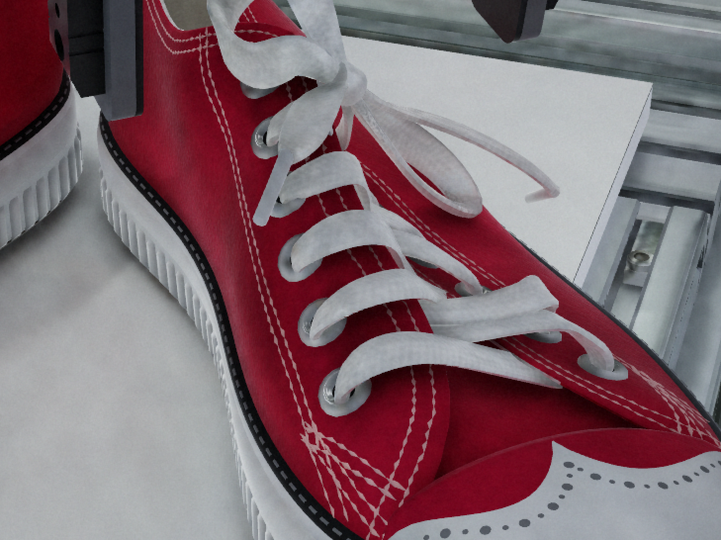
Looking at this photo, what's the depth of the point at (304,422)? Tell me briefly. Answer: Estimated at 11.1 inches.
Please determine how far apart the point at (640,230) and the point at (590,484) are. Tell me briefly. Answer: It's about 7.8 inches.
Does the point at (694,517) appear closer to the camera than the point at (640,230) in this picture? Answer yes or no. Answer: yes
Compute the depth of the point at (590,484) in camera coordinates. Tell me briefly. Answer: Somewhere near 10.3 inches.
Given the point at (713,9) and the point at (75,164), return the one farther from the camera. Tell me briefly. Answer: Probably the point at (713,9).
Give an estimate of the distance between the point at (713,9) and the point at (457,56). Tell me briefly. Answer: approx 3.7 inches
